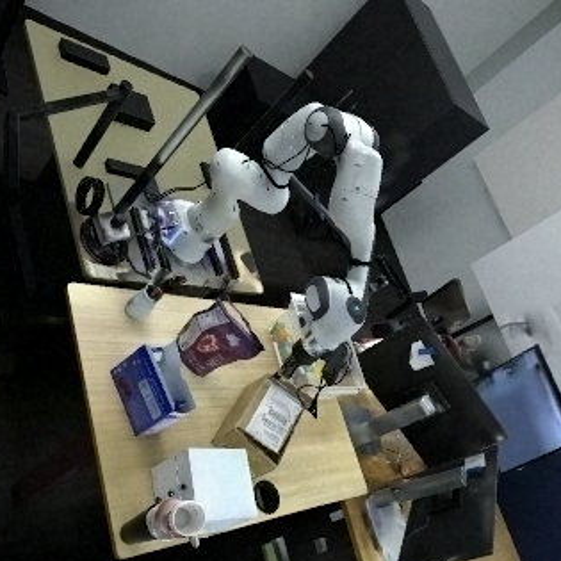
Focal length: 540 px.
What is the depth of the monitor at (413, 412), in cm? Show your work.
Real span ≈ 52.1 cm
Edge pixels: (374, 345), (443, 462)
Span in pixels = √((443 - 374)² + (462 - 345)²) = 136 px
Distance = focal length · real span / span in pixels = 540 · 52.1 / 136 = 206.9 cm
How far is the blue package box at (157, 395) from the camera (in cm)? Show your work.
Real span ≈ 19.2 cm
Edge pixels: (139, 347), (169, 425)
Span in pixels = √((169 - 139)² + (425 - 347)²) = 84 px
Distance = focal length · real span / span in pixels = 540 · 19.2 / 84 = 123.4 cm
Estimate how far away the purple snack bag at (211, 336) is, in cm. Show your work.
Real span ≈ 15.8 cm
Edge pixels: (196, 313), (229, 363)
Span in pixels = √((229 - 196)² + (363 - 313)²) = 60 px
Distance = focal length · real span / span in pixels = 540 · 15.8 / 60 = 142.2 cm
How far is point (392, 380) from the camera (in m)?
1.96
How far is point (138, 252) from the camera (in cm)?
163.0
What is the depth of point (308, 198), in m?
1.97
